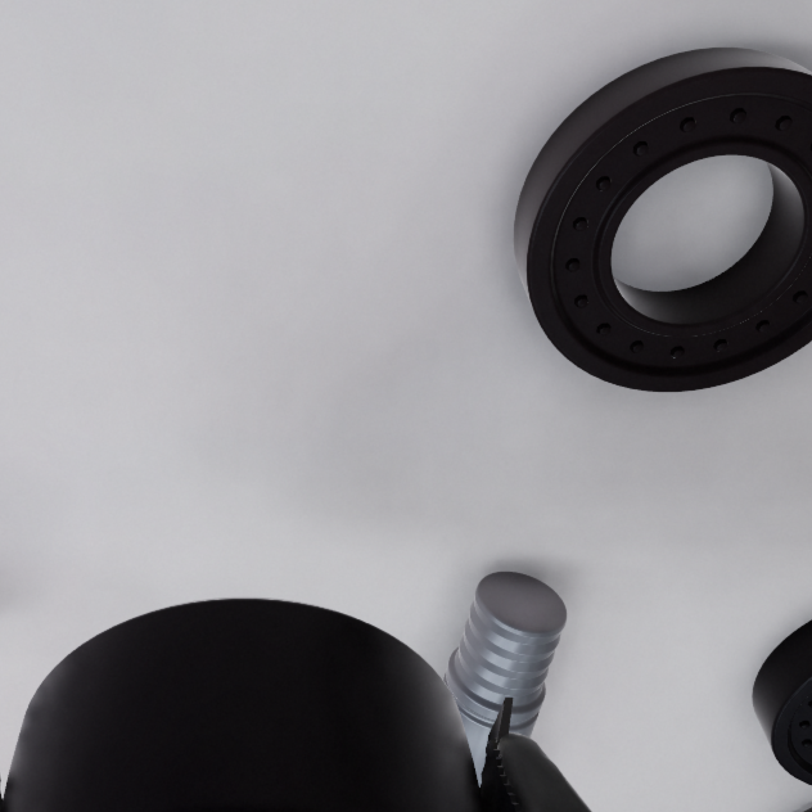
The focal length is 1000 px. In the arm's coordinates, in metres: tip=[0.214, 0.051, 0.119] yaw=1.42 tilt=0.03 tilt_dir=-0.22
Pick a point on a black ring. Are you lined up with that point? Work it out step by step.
Black ring: at (801, 747)
Where the gripper would land: (243, 458)
Error right in the picture ≈ 0.092 m
Error up in the picture ≈ -0.056 m
Picture right, in the arm's axes = (cos(yaw), sin(yaw)) = (cos(1.42), sin(1.42)) = (0.150, 0.989)
Picture up, in the arm's axes = (-sin(yaw), cos(yaw)) = (-0.989, 0.150)
Move = error right · picture right + error up · picture up = 0.092 · (0.150, 0.989) + (-0.056) · (-0.989, 0.150) = (0.069, 0.083) m
New position = tip + move = (0.214, 0.051) + (0.069, 0.083) = (0.283, 0.134) m
Distance to move = √(0.069² + 0.083²) = 0.108 m
Lined up (within 0.02 m)? 0.108 ≥ 0.02, so no
